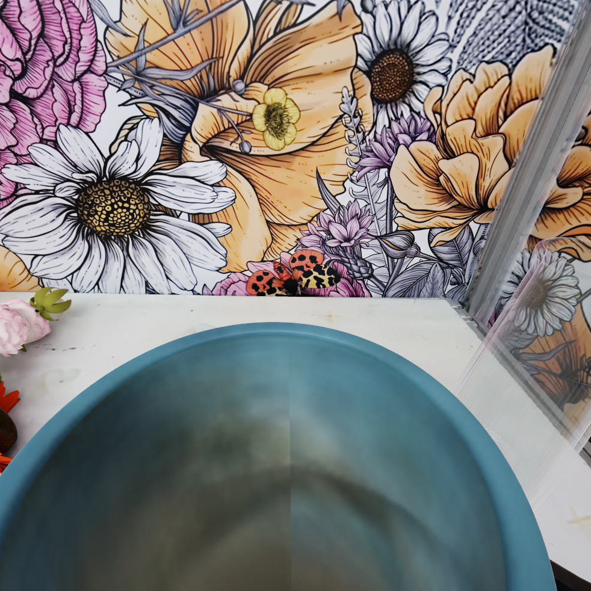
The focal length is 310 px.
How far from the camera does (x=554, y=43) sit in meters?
0.355

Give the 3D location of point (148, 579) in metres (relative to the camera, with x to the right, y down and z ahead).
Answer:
(-0.041, 0.079, 0.085)

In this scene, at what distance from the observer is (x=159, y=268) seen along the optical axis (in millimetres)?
479

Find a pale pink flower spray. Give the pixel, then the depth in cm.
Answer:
(24,325), 31.8 cm

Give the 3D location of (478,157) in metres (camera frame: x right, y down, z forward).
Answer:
(0.249, -0.188, 0.418)

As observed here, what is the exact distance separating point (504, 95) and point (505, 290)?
266 mm

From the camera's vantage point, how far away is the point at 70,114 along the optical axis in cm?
36.6

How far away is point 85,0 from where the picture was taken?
0.317 metres

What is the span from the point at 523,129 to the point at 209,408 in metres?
0.517

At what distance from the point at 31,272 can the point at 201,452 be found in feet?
1.801

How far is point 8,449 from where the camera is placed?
0.836 feet

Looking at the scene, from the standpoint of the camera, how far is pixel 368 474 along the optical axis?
0.083 m

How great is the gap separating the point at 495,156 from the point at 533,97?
0.234ft

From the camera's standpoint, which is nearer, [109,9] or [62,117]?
[109,9]

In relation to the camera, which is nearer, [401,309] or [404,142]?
[404,142]

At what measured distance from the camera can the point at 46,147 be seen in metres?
0.383

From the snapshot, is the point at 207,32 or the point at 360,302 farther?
the point at 360,302

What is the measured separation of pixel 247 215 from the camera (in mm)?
441
